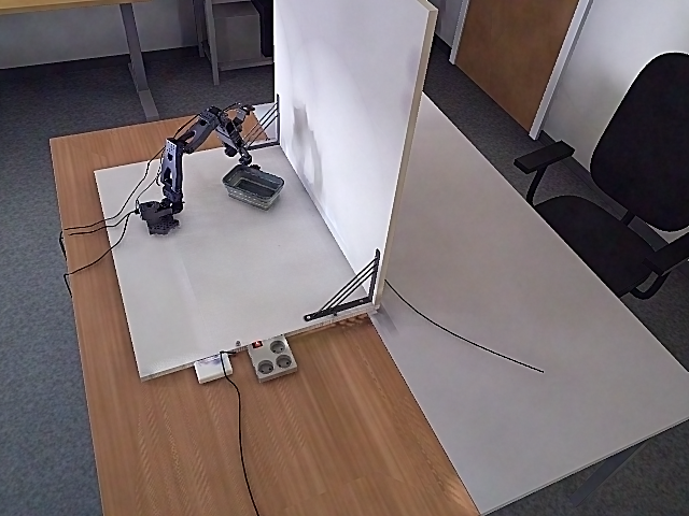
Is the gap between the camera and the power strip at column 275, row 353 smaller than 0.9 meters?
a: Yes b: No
b
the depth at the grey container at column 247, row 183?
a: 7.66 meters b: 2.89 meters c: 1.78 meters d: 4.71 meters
c
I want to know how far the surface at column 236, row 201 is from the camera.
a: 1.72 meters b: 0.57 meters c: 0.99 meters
a
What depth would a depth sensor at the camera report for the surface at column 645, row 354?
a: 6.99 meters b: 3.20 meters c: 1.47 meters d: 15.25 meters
c
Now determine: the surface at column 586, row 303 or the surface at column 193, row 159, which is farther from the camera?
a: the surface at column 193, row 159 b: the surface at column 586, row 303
a
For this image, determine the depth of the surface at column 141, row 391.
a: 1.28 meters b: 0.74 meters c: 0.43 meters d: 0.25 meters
a
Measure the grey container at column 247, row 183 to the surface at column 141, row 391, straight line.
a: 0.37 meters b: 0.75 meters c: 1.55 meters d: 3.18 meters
b
